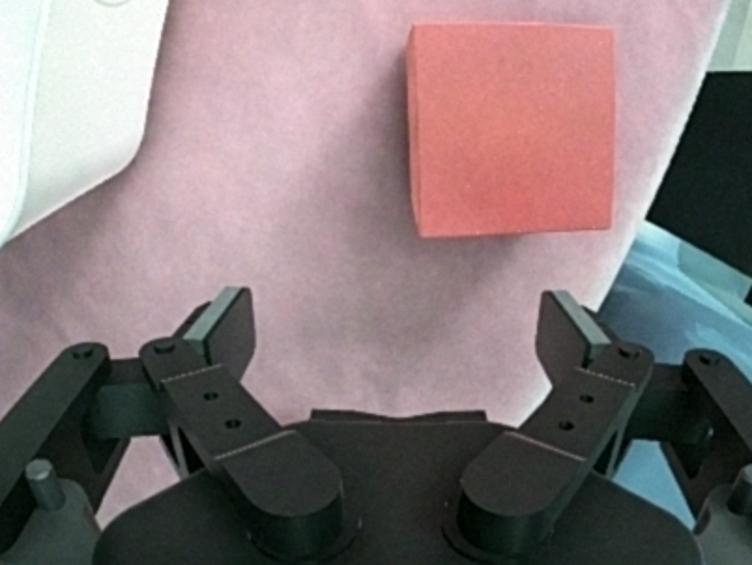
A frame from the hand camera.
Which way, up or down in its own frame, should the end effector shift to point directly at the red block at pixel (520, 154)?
Up.
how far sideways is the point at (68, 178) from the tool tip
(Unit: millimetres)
Left: 117 millimetres.
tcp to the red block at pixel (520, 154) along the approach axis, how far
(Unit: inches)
1.1 inches.
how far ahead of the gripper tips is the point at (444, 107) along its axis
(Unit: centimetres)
2.7 centimetres.
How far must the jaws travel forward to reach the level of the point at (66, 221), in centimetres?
9.2 centimetres.
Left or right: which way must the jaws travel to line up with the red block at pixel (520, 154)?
Right.
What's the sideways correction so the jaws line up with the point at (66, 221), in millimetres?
Left: 183 millimetres.
